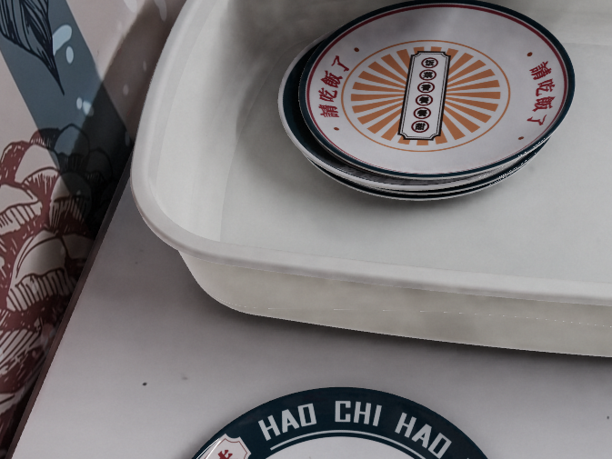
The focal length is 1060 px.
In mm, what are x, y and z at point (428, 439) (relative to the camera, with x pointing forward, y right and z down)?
(555, 64, 110)

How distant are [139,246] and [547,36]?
0.995 ft

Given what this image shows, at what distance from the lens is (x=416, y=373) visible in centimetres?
59.7

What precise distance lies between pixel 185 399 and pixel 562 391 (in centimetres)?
20.9

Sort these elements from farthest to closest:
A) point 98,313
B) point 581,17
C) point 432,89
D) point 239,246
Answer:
point 581,17 > point 432,89 > point 98,313 > point 239,246

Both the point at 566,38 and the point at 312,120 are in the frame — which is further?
the point at 566,38

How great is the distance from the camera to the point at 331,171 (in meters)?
0.650

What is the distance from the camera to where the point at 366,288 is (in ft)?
1.828

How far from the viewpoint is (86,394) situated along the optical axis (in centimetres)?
60.7

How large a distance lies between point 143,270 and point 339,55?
20.2 cm

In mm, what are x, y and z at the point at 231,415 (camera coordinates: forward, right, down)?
(590, -41, 103)

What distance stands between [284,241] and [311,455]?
0.496ft

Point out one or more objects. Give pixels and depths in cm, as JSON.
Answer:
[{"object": "white plate", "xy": [385, 114], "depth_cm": 69.1}]

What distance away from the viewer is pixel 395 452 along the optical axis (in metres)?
0.558

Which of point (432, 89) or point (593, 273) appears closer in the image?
point (593, 273)

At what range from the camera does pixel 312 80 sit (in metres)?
0.708

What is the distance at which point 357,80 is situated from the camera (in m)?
0.717

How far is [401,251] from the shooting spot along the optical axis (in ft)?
2.130
